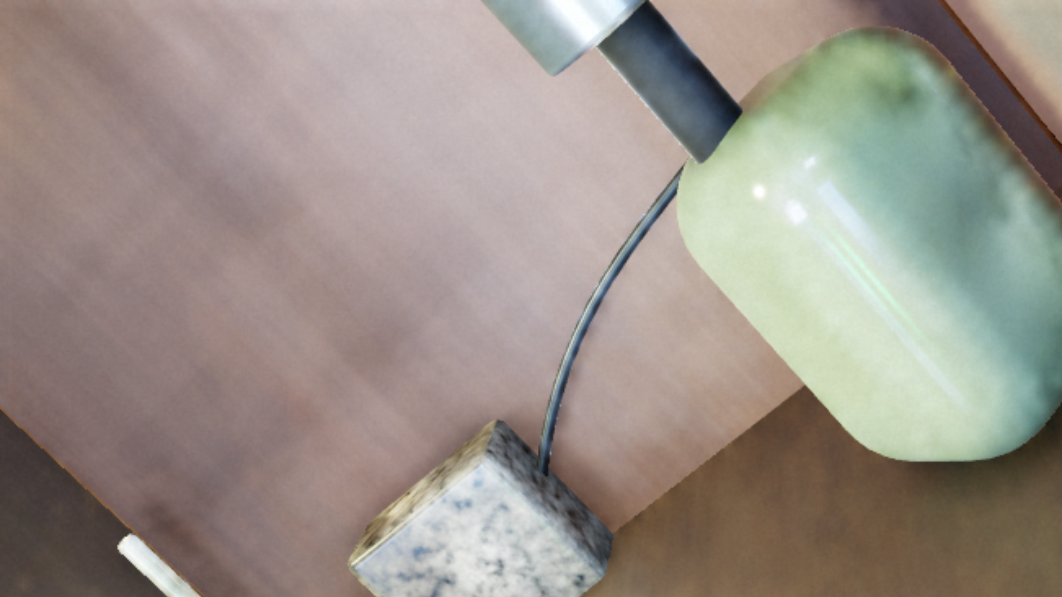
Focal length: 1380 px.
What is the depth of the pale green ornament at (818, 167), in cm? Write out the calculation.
Actual size ≈ 7.2 cm
Endpoints: (699, 266), (949, 60)
Size in the image = √((949 - 699)² + (266 - 60)²) = 324 px
Distance = focal length · actual size / size in the image = 1380 · 7.2 / 324 = 30.7 cm
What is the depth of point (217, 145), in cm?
45.1
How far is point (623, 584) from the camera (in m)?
0.442
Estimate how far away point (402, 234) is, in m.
0.457
